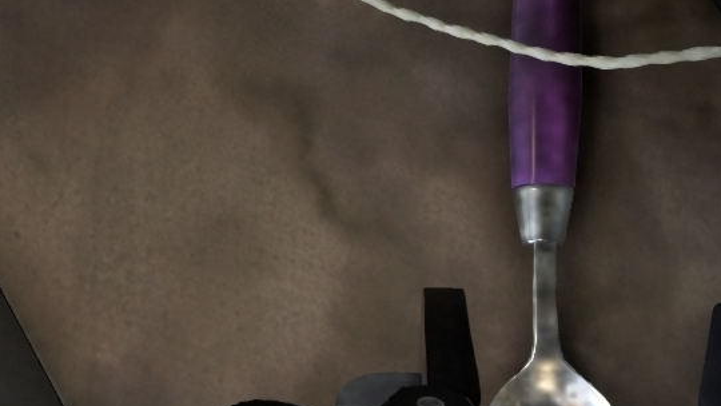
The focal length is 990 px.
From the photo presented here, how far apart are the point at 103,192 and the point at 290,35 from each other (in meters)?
0.053

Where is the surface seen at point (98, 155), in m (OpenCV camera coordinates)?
(-0.056, -0.010, 0.214)

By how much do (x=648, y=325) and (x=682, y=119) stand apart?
45mm

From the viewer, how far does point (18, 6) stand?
22.1cm

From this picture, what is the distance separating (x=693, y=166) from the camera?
21.1cm

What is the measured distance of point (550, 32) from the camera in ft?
0.665

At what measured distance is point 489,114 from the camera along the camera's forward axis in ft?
0.701

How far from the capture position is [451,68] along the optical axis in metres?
0.216

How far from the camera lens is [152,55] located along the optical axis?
218mm

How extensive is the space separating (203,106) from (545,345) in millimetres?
88

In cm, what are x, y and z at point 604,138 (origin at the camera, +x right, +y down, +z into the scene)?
(5.2, -1.4, 21.2)

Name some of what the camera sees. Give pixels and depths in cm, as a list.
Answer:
- string (704, 52): 17.1 cm

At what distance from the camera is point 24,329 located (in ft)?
0.678

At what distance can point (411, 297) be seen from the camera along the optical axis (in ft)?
0.676

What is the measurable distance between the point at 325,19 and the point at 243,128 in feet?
0.100
